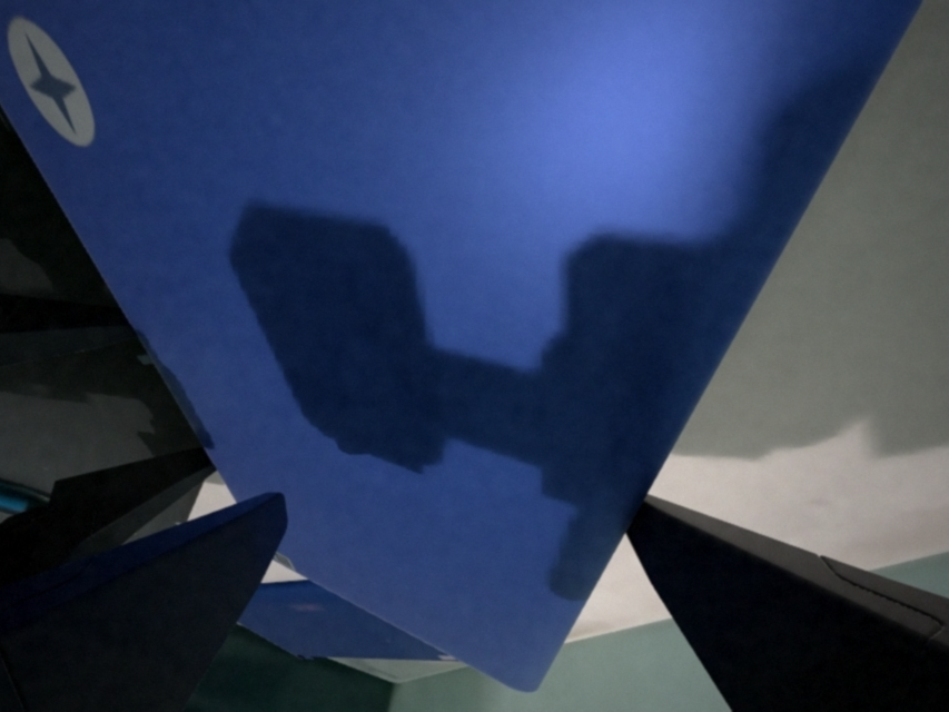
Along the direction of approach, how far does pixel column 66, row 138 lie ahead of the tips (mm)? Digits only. 15
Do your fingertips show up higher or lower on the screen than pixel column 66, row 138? lower
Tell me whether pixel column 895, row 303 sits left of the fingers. no
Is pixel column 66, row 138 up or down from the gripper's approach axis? up
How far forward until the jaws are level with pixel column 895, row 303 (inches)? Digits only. 1.0
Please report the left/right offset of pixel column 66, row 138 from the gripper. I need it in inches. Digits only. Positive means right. -3.5
